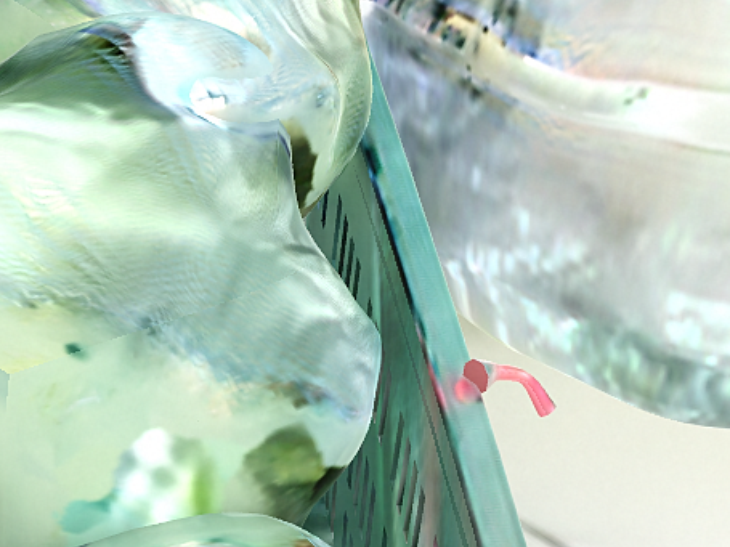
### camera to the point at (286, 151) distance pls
About 126 cm

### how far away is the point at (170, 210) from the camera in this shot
About 121 cm

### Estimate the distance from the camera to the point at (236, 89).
About 126 cm

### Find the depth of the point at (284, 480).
About 119 cm

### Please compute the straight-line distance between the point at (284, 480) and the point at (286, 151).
About 13 cm

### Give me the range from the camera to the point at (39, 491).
About 117 cm

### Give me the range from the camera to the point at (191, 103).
About 125 cm

